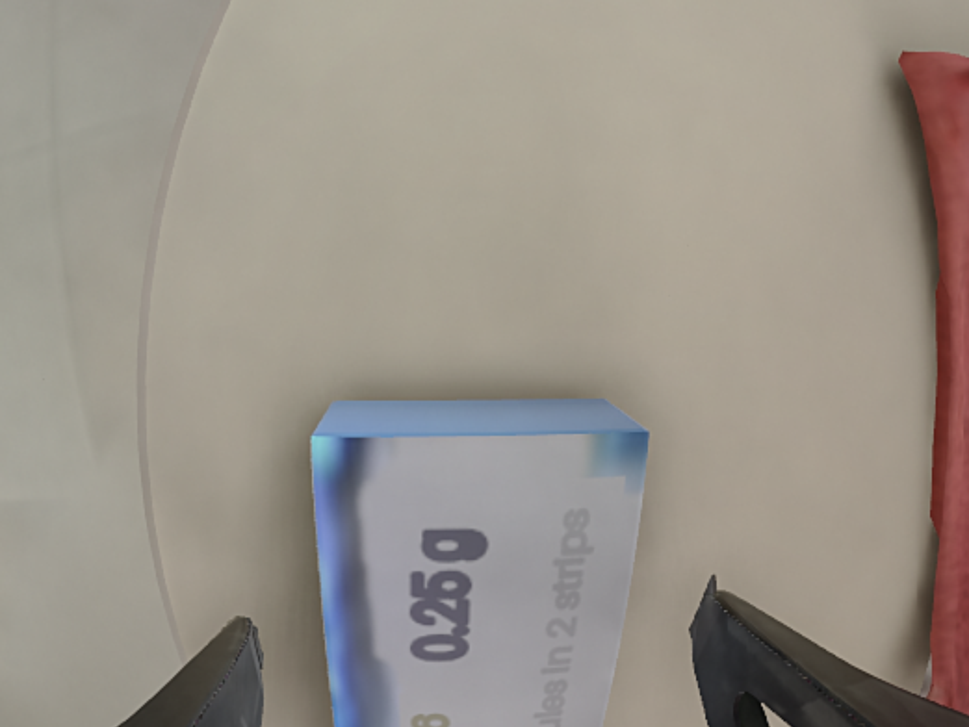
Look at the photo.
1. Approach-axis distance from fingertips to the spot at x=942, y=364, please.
2.4 cm
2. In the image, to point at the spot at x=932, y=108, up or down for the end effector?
up
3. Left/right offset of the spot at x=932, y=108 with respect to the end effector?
right: 9.4 cm
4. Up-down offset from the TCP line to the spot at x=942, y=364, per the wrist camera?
up: 4.0 cm
